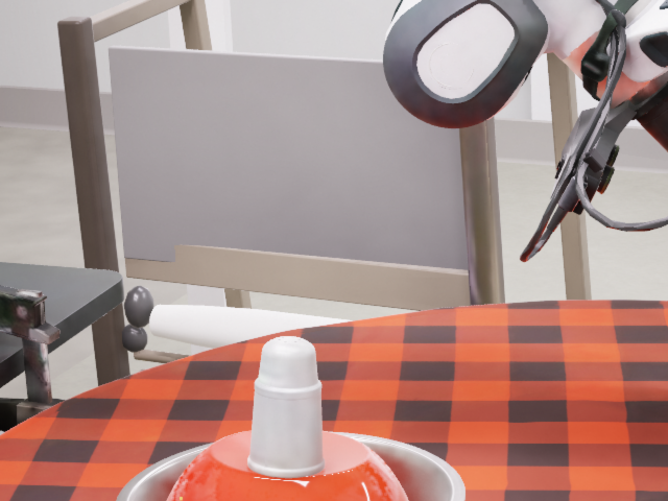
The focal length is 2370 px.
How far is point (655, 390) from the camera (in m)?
1.68
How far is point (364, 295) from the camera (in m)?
2.66
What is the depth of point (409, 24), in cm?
151.6
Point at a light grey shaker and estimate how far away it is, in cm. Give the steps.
Location: (289, 375)
Edges: (285, 336), (285, 477)
Span in pixels = 477 − 336 = 141 px
Actual span ≈ 7.7 cm
Distance = focal length × actual span / span in pixels = 2370 × 7.7 / 141 = 129.4 cm
